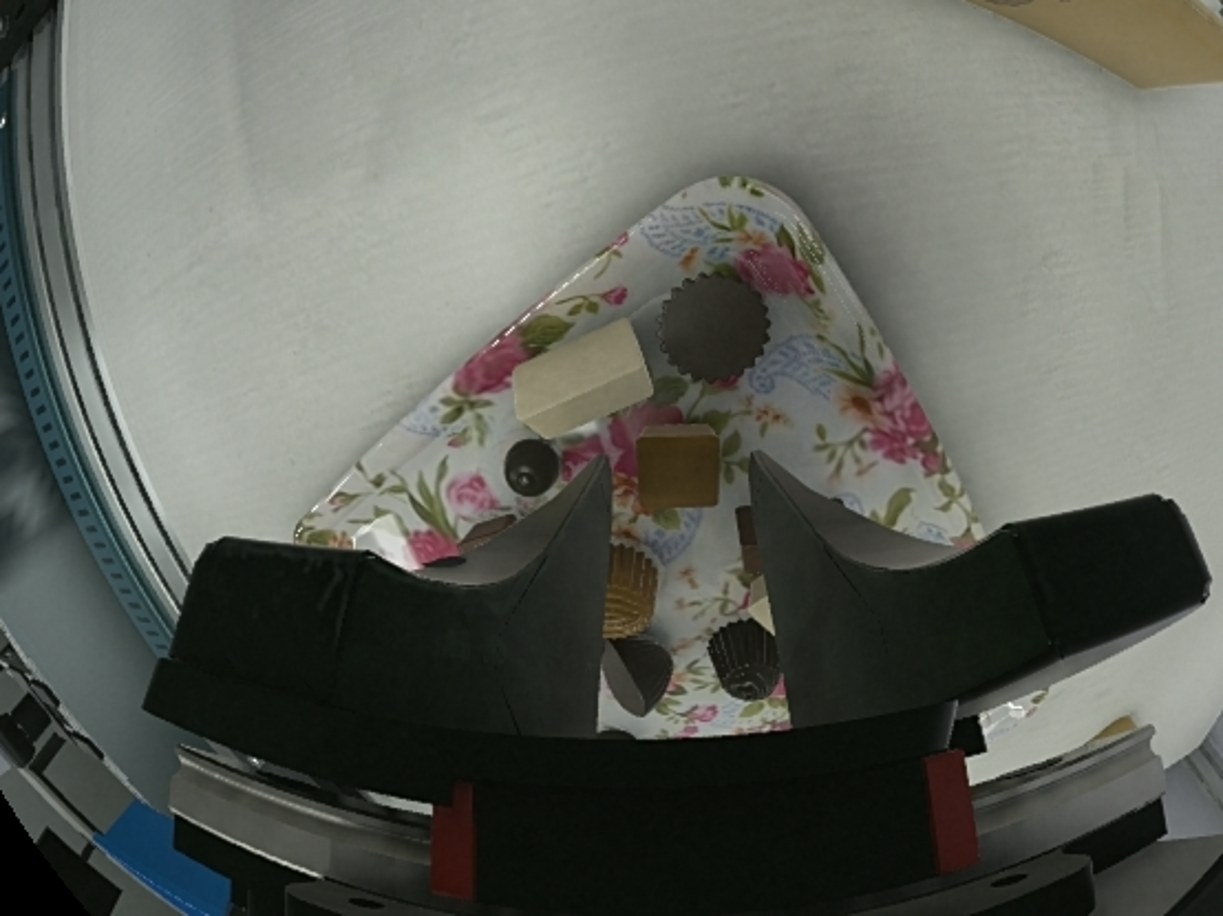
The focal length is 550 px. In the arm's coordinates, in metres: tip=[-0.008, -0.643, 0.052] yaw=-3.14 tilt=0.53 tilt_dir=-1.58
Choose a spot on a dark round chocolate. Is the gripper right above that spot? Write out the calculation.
Dark round chocolate: pixel (727, 343)
Spot straight below the gripper: (674, 440)
Offset right in the picture ≈ 0.015 m
Offset up in the picture ≈ 0.025 m
Picture right, in the arm's axes = (cos(yaw), sin(yaw)) = (cos(-3.14), sin(-3.14)) = (-1.000, -0.002)
Picture up, in the arm's axes = (-sin(yaw), cos(yaw)) = (0.002, -1.000)
Move = offset right × picture right + offset up × picture up = 0.015 × (-1.000, -0.002) + 0.025 × (0.002, -1.000) = (-0.015, -0.025) m
Goal = tip + move = (-0.008, -0.643) + (-0.015, -0.025) = (-0.023, -0.668) m
Distance to move = √((-0.015)² + (-0.025)²) = 0.029 m
Lined up (within 0.02 m)? 0.029 ≥ 0.02, so no
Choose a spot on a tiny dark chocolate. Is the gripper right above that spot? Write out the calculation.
Tiny dark chocolate: pixel (533, 458)
Spot straight below the gripper: (674, 440)
Offset right in the picture ≈ -0.041 m
Offset up in the picture ≈ -0.007 m
Picture right, in the arm's axes = (cos(yaw), sin(yaw)) = (cos(-3.14), sin(-3.14)) = (-1.000, -0.002)
Picture up, in the arm's axes = (-sin(yaw), cos(yaw)) = (0.002, -1.000)
Move = offset right × picture right + offset up × picture up = -0.041 × (-1.000, -0.002) + (-0.007) × (0.002, -1.000) = (0.041, 0.007) m
Goal = tip + move = (-0.008, -0.643) + (0.041, 0.007) = (0.033, -0.636) m
Distance to move = √(0.041² + 0.007²) = 0.042 m
Lined up (within 0.02 m)? 0.042 ≥ 0.02, so no
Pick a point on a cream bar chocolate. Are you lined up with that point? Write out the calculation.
Cream bar chocolate: pixel (601, 385)
Spot straight below the gripper: (674, 440)
Offset right in the picture ≈ -0.017 m
Offset up in the picture ≈ 0.018 m
Picture right, in the arm's axes = (cos(yaw), sin(yaw)) = (cos(-3.14), sin(-3.14)) = (-1.000, -0.002)
Picture up, in the arm's axes = (-sin(yaw), cos(yaw)) = (0.002, -1.000)
Move = offset right × picture right + offset up × picture up = -0.017 × (-1.000, -0.002) + 0.018 × (0.002, -1.000) = (0.017, -0.018) m
Goal = tip + move = (-0.008, -0.643) + (0.017, -0.018) = (0.009, -0.661) m
Distance to move = √(0.017² + (-0.018)²) = 0.025 m
Lined up (within 0.02 m)? 0.025 ≥ 0.02, so no
